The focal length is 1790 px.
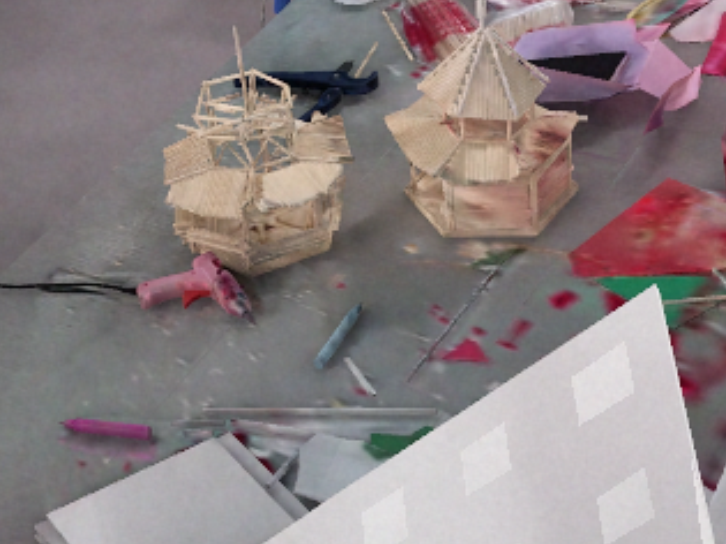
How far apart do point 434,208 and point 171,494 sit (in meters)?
0.55

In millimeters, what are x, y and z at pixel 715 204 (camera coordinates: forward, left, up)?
(2155, -426, 82)

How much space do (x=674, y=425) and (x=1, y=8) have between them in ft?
10.58

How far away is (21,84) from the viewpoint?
12.653ft

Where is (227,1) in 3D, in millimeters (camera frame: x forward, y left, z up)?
(4047, 308, 613)

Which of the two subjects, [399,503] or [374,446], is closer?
[399,503]

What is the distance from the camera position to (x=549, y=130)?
2126 mm

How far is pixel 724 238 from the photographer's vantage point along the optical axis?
209.9 cm

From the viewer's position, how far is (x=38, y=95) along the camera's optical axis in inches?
150.29

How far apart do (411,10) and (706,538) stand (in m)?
1.58

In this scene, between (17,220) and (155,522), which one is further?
(17,220)

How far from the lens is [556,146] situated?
2.11m

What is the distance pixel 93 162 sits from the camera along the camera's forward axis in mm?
3614

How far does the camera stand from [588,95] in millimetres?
2279

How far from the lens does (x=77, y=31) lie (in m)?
4.00

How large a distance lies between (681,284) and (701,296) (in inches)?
1.19

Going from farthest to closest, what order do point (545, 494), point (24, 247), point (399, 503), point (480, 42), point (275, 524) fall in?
point (24, 247), point (480, 42), point (275, 524), point (399, 503), point (545, 494)
